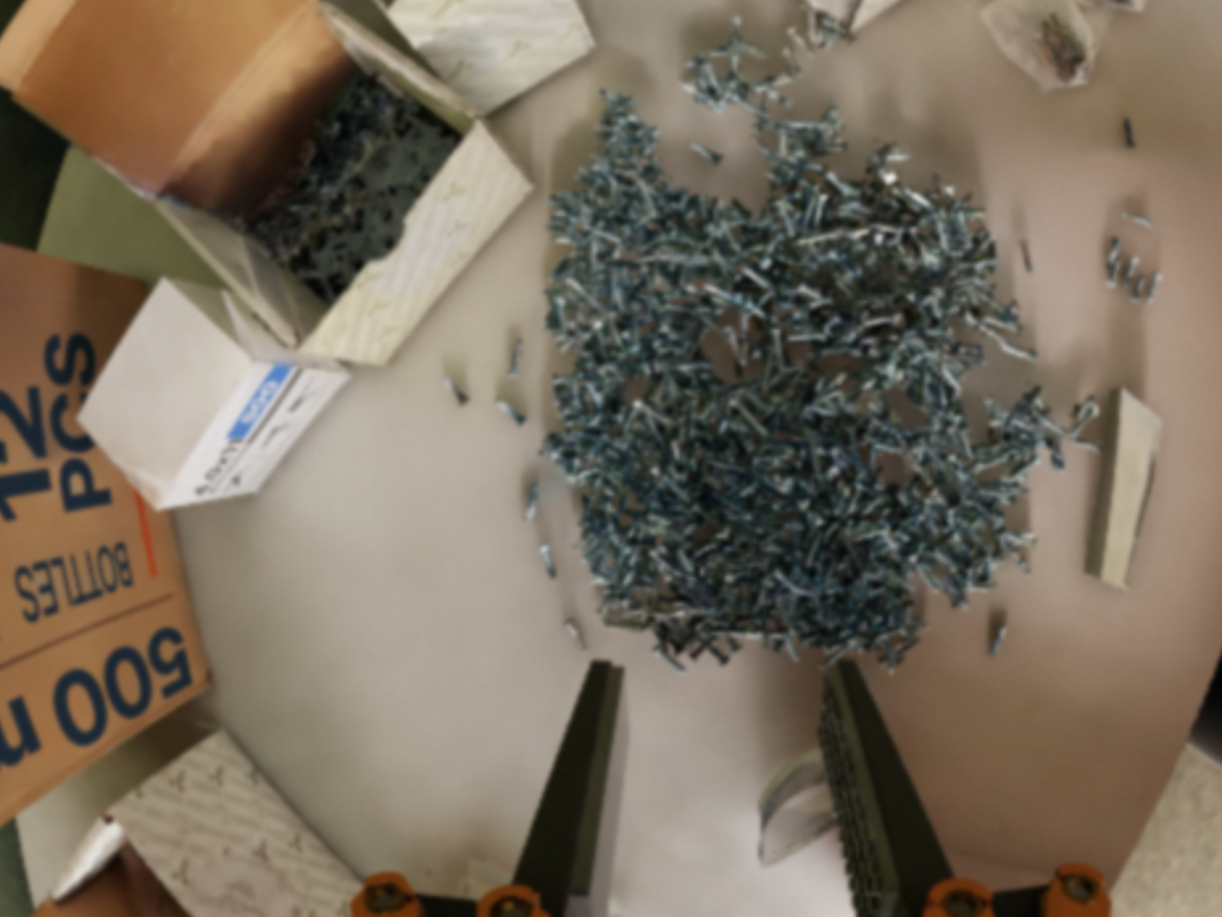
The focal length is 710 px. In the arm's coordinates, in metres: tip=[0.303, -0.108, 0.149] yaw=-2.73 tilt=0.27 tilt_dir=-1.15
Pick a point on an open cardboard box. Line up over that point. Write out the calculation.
Open cardboard box: at (212, 77)
Spot straight below the gripper: (712, 557)
Gap right in the image ≈ -0.233 m
Gap up in the image ≈ 0.244 m
Image right, in the arm's axes = (cos(yaw), sin(yaw)) = (cos(-2.73), sin(-2.73)) = (-0.916, -0.400)
Image up, in the arm's axes = (-sin(yaw), cos(yaw)) = (0.400, -0.916)
Move = gap right × image right + gap up × image up = -0.233 × (-0.916, -0.400) + 0.244 × (0.400, -0.916) = (0.311, -0.130) m
Target = tip + move = (0.303, -0.108) + (0.311, -0.130) = (0.614, -0.238) m
Distance to move = √(0.311² + (-0.130)²) = 0.337 m
Already lined up (within 0.02 m)? 0.337 ≥ 0.02, so no
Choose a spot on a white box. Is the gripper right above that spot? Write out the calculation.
White box: at (209, 409)
Spot straight below the gripper: (712, 557)
Gap right in the image ≈ -0.225 m
Gap up in the image ≈ 0.081 m
Image right, in the arm's axes = (cos(yaw), sin(yaw)) = (cos(-2.73), sin(-2.73)) = (-0.916, -0.400)
Image up, in the arm's axes = (-sin(yaw), cos(yaw)) = (0.400, -0.916)
Move = gap right × image right + gap up × image up = -0.225 × (-0.916, -0.400) + 0.081 × (0.400, -0.916) = (0.239, 0.016) m
Target = tip + move = (0.303, -0.108) + (0.239, 0.016) = (0.542, -0.092) m
Distance to move = √(0.239² + 0.016²) = 0.240 m
Lined up (within 0.02 m)? 0.240 ≥ 0.02, so no
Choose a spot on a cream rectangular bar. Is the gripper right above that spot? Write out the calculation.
Cream rectangular bar: at (1125, 470)
Spot straight below the gripper: (712, 557)
Gap right in the image ≈ 0.222 m
Gap up in the image ≈ 0.048 m
Image right, in the arm's axes = (cos(yaw), sin(yaw)) = (cos(-2.73), sin(-2.73)) = (-0.916, -0.400)
Image up, in the arm's axes = (-sin(yaw), cos(yaw)) = (0.400, -0.916)
Move = gap right × image right + gap up × image up = 0.222 × (-0.916, -0.400) + 0.048 × (0.400, -0.916) = (-0.184, -0.133) m
Target = tip + move = (0.303, -0.108) + (-0.184, -0.133) = (0.119, -0.241) m
Distance to move = √((-0.184)² + (-0.133)²) = 0.227 m
Lined up (within 0.02 m)? 0.227 ≥ 0.02, so no
